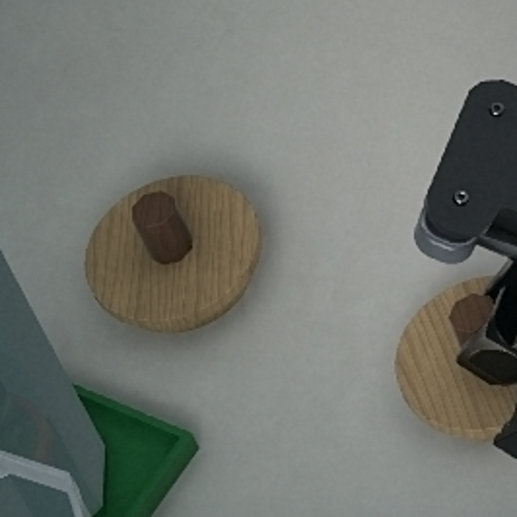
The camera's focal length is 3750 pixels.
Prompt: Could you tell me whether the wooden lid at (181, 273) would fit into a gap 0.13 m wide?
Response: yes

